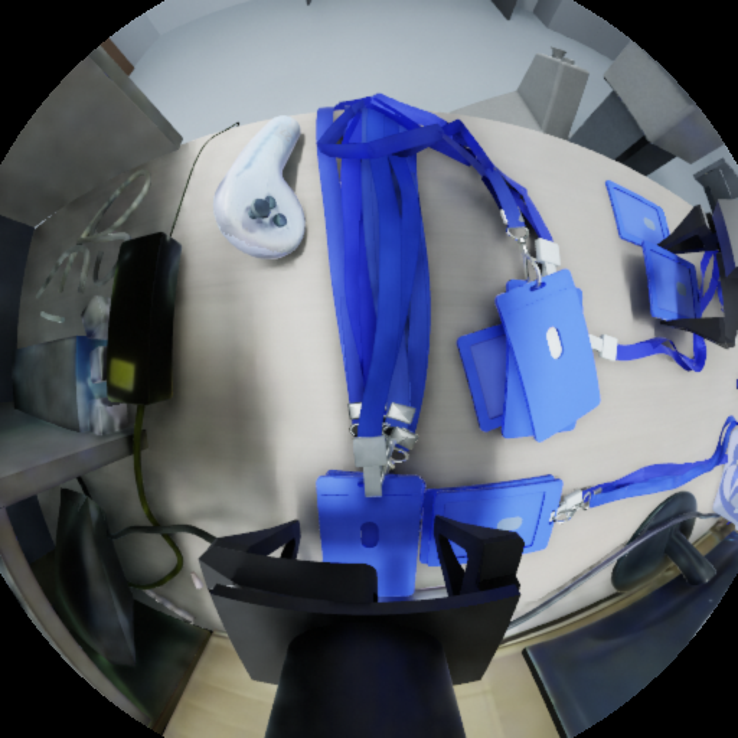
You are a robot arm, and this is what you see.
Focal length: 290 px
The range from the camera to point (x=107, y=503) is 20.1 cm.
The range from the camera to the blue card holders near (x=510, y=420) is 18.3 cm.
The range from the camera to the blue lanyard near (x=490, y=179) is 15.9 cm.
